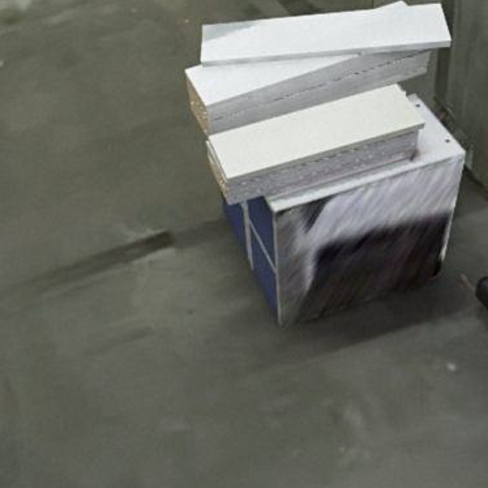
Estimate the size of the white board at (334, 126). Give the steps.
Real size: about 40.2 cm
Opposite edges: (217, 160), (412, 105)
Apparent size = sqrt((412 - 217)^2 + (160 - 105)^2) = 203 px
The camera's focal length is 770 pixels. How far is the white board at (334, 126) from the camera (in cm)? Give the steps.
Distance from the camera = focal length * real size / apparent size = 770 * 40.2 / 203 = 152.5 cm
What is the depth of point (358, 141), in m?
1.485
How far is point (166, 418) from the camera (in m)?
1.709
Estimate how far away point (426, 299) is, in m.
1.804
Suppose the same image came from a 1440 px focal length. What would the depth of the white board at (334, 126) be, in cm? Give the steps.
Distance from the camera = focal length * real size / apparent size = 1440 * 40.2 / 203 = 285.2 cm
